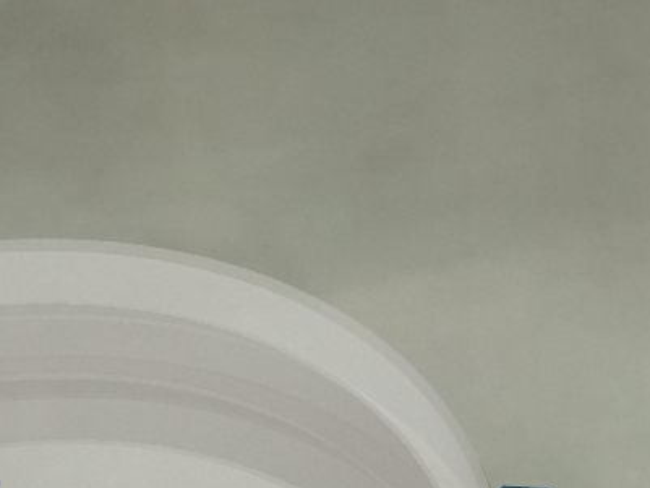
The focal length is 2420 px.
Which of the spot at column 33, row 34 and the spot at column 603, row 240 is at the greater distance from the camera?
The spot at column 33, row 34
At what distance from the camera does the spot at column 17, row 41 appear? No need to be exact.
31 cm
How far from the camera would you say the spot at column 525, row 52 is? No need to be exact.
30 cm
